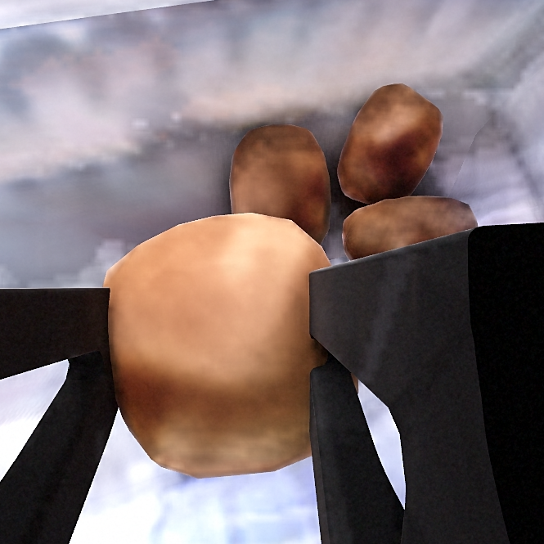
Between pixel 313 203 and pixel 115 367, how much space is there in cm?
6.4

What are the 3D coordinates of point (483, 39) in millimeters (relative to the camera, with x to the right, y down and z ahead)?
(62, -68, 132)

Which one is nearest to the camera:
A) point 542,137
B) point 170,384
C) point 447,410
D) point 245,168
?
point 447,410

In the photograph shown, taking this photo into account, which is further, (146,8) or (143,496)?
(143,496)

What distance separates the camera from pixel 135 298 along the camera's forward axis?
7.4 cm

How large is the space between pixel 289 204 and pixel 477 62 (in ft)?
0.268

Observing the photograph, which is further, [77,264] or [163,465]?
[77,264]

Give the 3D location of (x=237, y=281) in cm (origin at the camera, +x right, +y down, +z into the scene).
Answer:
(-0.5, 0.2, 7.2)

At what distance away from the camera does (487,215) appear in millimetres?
144

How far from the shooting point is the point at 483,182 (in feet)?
0.478

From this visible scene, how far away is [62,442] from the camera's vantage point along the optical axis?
0.218ft

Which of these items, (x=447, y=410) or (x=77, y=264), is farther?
(x=77, y=264)

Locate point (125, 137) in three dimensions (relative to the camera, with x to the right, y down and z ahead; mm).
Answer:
(-40, -37, 127)

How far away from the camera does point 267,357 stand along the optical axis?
0.232 feet

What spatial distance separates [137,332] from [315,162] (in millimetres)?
68

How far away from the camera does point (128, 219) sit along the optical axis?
5.00 inches

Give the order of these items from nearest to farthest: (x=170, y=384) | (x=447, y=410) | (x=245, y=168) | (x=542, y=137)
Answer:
(x=447, y=410), (x=170, y=384), (x=245, y=168), (x=542, y=137)

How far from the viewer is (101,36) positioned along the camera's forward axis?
0.093 metres

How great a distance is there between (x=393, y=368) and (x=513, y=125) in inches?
5.91

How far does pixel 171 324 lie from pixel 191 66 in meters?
0.067

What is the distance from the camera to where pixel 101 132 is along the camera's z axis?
0.122m

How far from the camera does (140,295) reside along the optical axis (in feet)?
0.243

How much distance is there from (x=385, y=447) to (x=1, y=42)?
0.395 ft
